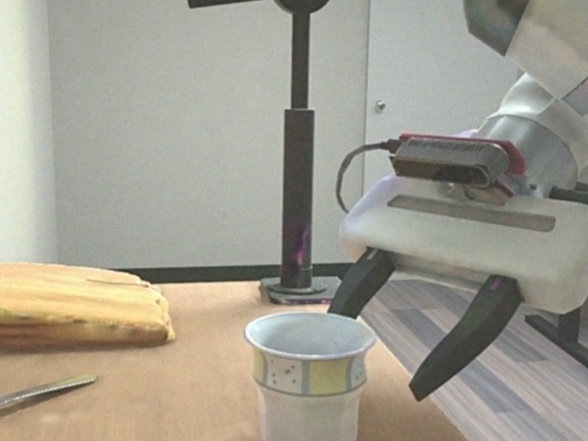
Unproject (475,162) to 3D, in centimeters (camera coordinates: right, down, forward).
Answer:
(12.3, -4.0, 54.1)

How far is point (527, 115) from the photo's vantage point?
607 millimetres

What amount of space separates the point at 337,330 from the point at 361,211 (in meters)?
0.15

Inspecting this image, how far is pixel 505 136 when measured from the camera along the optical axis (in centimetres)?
59.7

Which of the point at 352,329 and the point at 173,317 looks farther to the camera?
the point at 173,317

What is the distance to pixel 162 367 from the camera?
649 millimetres

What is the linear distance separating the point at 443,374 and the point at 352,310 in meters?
0.10

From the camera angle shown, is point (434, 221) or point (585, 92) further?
point (434, 221)

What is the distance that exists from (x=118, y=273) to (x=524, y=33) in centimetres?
49.0

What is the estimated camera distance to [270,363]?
1.559 feet

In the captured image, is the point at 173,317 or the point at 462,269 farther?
the point at 173,317

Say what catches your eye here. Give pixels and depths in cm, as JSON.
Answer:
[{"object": "white patterned cup", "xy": [302, 377], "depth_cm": 46.8}, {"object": "yellow ridged block", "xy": [61, 320], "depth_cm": 67.9}]

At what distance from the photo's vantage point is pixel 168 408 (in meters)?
0.57

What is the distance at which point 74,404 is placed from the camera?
57.2 cm

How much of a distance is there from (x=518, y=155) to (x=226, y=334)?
0.32 meters

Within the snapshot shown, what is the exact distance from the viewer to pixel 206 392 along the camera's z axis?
60.1 cm

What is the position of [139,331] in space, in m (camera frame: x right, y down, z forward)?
(-0.138, 0.099, 0.692)

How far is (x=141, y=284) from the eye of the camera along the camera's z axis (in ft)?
2.66
